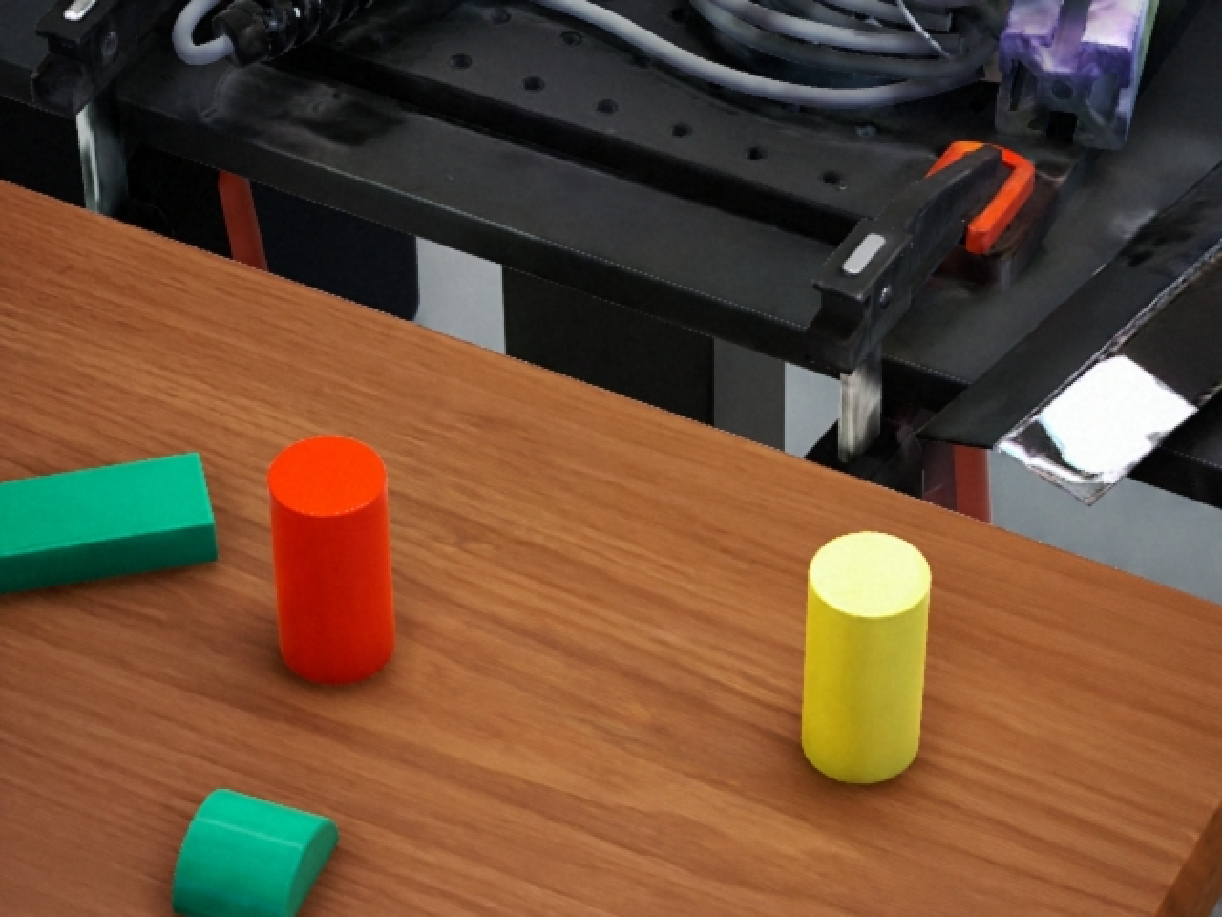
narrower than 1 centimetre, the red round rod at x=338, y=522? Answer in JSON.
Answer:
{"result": false}
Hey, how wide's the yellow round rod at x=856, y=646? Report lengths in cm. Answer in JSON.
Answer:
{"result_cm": 2.9}
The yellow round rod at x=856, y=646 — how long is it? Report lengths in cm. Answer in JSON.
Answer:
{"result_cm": 6.6}
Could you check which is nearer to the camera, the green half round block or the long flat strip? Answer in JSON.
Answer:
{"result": "green half round block"}
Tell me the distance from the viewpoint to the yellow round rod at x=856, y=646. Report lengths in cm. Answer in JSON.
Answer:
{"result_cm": 112.8}
